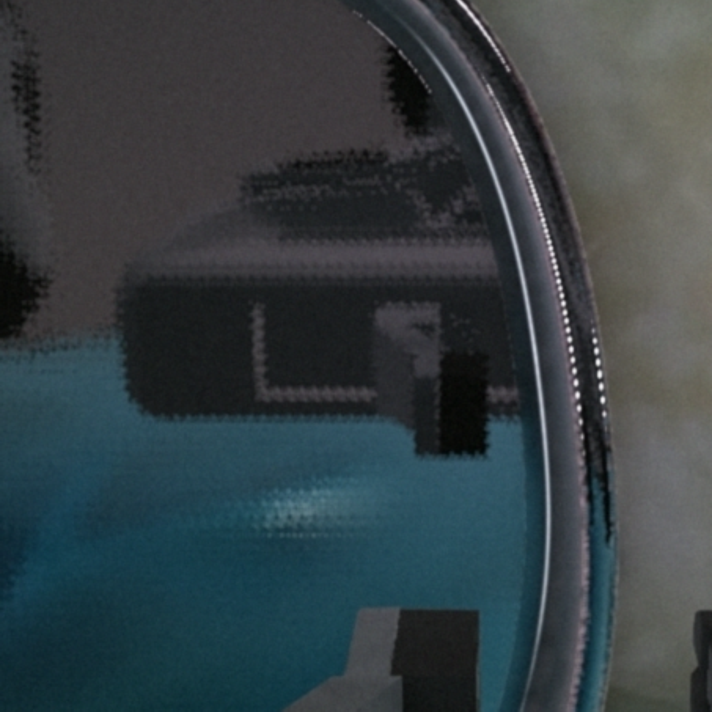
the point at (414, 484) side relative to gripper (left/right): Left
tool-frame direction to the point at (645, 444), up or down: Up
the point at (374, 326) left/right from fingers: Left by 3 centimeters
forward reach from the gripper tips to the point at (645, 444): 4 centimeters
